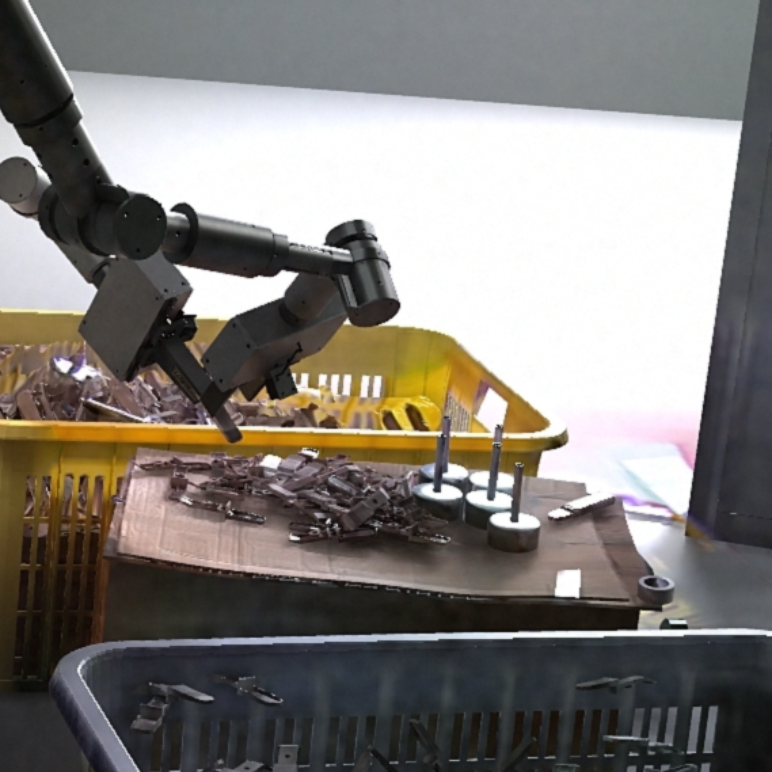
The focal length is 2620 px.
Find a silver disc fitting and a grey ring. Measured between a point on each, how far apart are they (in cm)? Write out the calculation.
Silver disc fitting: at (449, 501), depth ≈ 301.6 cm
Grey ring: at (657, 592), depth ≈ 283.0 cm
Gap in the image plane ≈ 23.6 cm
Depth gap = 301.6 - 283.0 = 18.6 cm
Straight-line distance = √(gap in the image plane² + depth gap²) = √(23.6² + 18.6²) = 30.0 cm
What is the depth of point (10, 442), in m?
3.165
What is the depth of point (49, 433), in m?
3.143
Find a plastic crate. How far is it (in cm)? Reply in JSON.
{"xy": [337, 680], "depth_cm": 251.3}
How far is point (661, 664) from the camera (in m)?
2.625
